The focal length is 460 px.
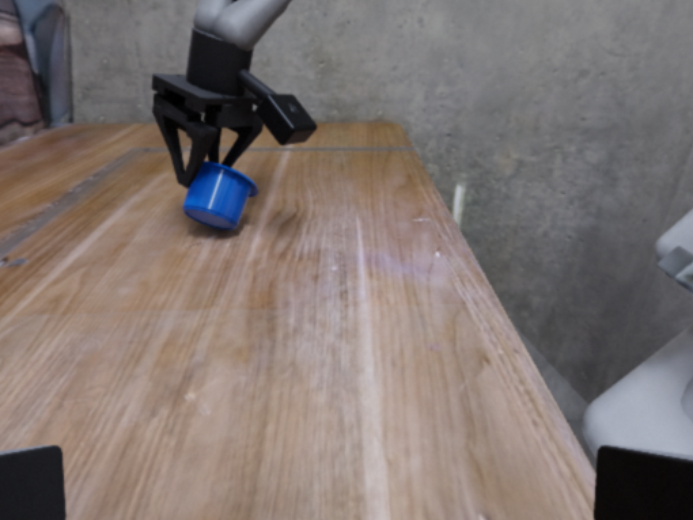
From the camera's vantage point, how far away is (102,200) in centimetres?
57.8

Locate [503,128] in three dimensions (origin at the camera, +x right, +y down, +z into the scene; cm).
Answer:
(33.8, -28.4, 101.1)

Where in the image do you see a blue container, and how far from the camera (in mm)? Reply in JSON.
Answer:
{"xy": [223, 193], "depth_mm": 456}

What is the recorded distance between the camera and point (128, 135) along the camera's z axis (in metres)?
0.90

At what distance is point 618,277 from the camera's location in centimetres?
117.6

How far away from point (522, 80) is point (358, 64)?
341mm

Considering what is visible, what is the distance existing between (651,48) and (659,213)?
0.37 metres

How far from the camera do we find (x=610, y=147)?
3.376 ft

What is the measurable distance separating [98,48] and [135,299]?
0.81m

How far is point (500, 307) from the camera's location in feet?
1.23

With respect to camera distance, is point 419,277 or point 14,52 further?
point 14,52

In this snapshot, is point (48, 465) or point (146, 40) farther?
point (146, 40)

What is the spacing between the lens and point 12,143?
83.5 centimetres

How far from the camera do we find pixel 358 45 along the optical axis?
0.94 meters

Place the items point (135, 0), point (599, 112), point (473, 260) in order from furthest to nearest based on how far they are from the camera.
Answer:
point (599, 112)
point (135, 0)
point (473, 260)

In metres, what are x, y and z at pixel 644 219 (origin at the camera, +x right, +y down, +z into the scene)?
(0.696, -0.094, 1.105)

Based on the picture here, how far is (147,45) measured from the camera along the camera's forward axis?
93.7 centimetres

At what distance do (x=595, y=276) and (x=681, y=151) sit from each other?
0.33 meters
